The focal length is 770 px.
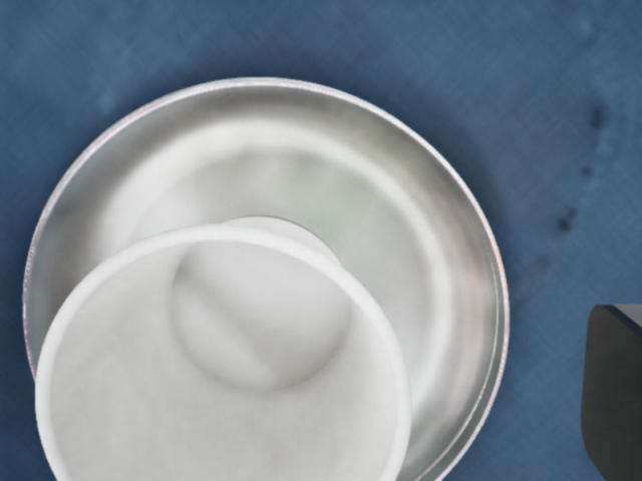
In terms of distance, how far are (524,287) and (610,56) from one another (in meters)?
0.072

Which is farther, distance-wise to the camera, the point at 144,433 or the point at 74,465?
the point at 144,433

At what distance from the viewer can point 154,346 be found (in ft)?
0.695

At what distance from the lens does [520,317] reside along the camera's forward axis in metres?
0.239

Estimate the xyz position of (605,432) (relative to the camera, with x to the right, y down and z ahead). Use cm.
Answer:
(3.7, 2.5, 10.1)

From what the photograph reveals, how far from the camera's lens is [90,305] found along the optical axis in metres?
0.158

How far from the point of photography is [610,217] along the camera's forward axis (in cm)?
23.3

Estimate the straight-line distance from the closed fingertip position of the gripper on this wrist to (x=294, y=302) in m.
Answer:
0.110

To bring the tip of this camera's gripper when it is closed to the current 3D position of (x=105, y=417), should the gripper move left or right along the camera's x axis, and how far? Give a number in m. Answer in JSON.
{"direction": "left", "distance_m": 0.044}

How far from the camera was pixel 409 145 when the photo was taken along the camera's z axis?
213mm

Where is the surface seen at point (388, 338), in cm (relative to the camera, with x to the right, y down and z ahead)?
(1.3, 1.9, 14.9)

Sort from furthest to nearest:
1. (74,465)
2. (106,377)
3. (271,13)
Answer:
(271,13) → (106,377) → (74,465)

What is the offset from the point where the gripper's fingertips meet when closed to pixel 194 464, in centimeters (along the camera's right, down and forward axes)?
(-2.6, 3.8, 7.6)

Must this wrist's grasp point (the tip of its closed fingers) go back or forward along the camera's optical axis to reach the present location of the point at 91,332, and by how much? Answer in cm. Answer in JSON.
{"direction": "forward", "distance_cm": 5.5}

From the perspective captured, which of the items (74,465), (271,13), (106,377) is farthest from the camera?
(271,13)

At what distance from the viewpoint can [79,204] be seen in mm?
220

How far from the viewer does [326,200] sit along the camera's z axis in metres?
0.225

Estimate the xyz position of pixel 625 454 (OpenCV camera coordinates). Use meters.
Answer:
(0.037, 0.026, 0.094)

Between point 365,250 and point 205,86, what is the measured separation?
0.066 metres

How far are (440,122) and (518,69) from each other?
27 mm

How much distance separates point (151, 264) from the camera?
0.606 feet

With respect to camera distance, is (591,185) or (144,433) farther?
(591,185)

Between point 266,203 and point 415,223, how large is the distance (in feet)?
0.144

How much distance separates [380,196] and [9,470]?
149mm

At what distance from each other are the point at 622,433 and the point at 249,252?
14.1 cm

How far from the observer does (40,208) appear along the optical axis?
0.761 ft

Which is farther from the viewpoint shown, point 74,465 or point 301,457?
point 301,457
